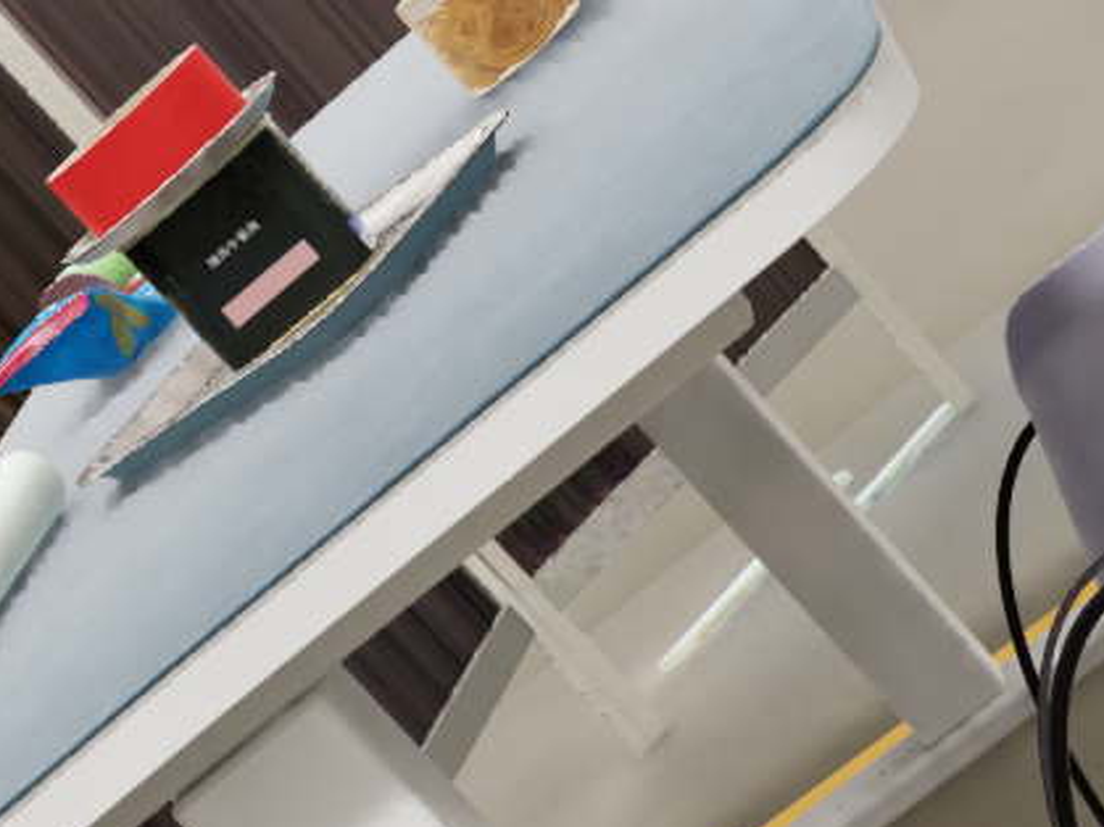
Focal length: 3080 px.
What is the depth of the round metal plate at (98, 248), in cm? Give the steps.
True size ≈ 12.8 cm
Edges: (78, 265), (273, 87)
Size in the image = sqrt((273 - 78)^2 + (265 - 87)^2) = 264 px
Depth = focal length * true size / size in the image = 3080 * 12.8 / 264 = 149.3 cm
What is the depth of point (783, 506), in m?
2.398
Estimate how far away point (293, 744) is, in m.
1.194
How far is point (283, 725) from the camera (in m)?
1.193
